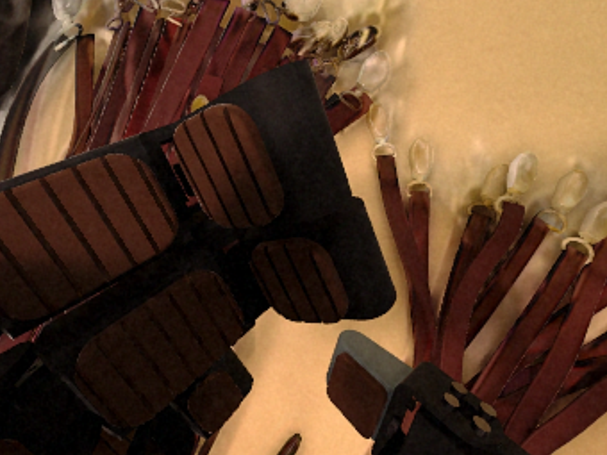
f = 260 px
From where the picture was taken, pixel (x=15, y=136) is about 22.6 centimeters away.
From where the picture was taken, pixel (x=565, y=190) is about 22.6 centimeters away.
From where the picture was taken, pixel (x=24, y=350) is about 4.4 centimeters away.
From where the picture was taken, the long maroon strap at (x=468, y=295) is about 22.5 centimeters away.
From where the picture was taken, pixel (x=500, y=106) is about 23.4 centimeters away.
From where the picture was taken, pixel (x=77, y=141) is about 24.0 centimeters away.
